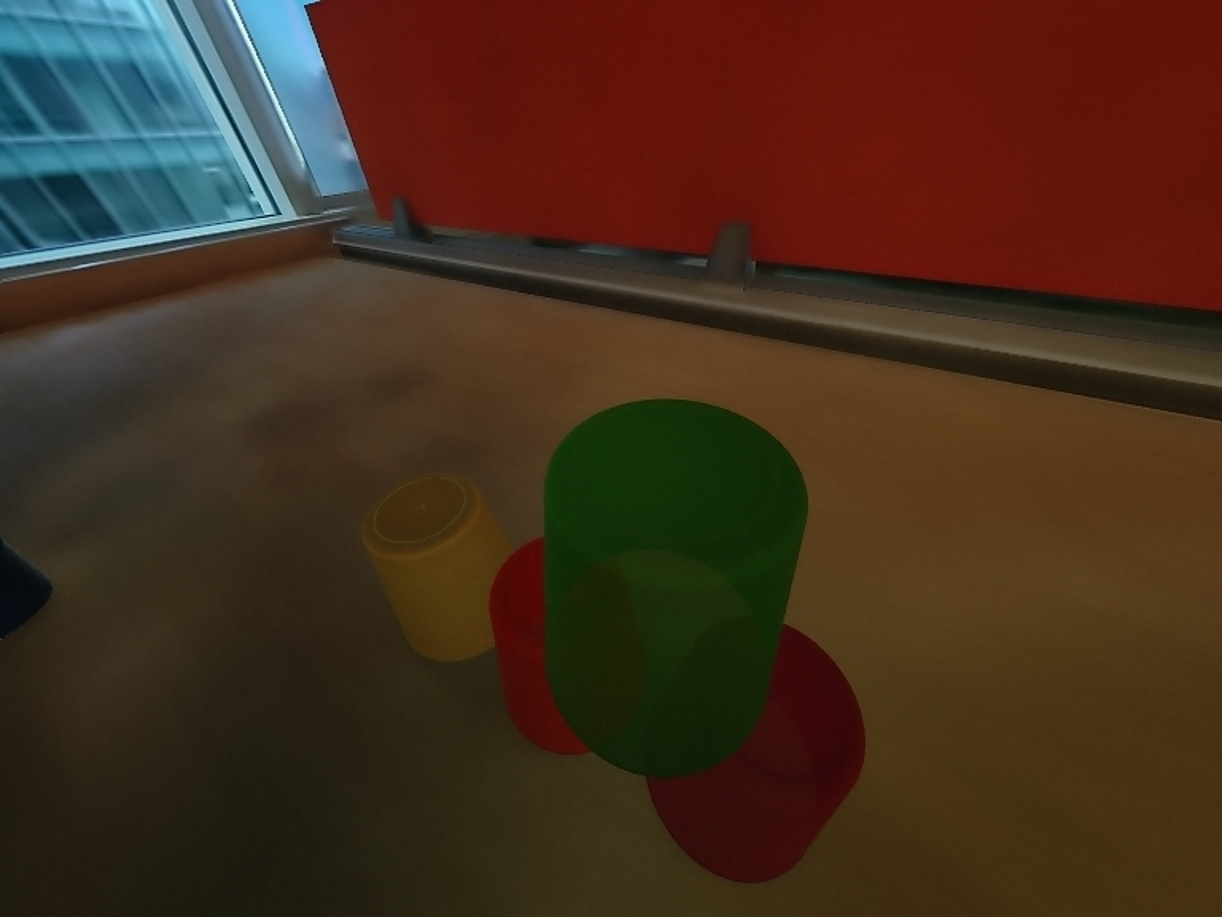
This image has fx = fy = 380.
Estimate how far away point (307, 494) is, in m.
0.312
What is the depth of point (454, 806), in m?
0.165
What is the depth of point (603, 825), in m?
0.160
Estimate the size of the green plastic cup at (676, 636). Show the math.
Real span ≈ 9.8 cm
Edge pixels: (676, 399), (676, 776)
Span in the image = 776 - 399 = 377 px
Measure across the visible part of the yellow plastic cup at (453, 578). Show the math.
Real span ≈ 10.1 cm
Edge pixels: (409, 479), (485, 650)
Span in the image = sqrt((485 - 409)^2 + (650 - 479)^2) = 187 px
